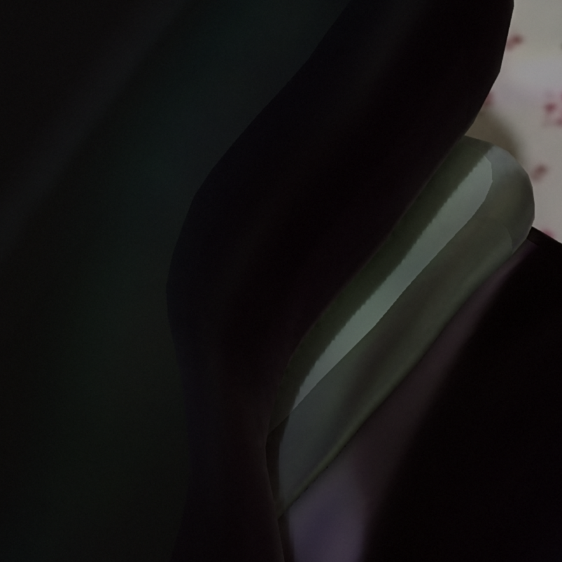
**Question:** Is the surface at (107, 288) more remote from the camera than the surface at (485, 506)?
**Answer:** no

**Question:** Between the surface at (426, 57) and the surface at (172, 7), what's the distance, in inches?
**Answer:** 2.2

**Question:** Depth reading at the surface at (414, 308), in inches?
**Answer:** 21.6

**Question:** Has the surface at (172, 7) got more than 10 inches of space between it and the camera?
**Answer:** yes

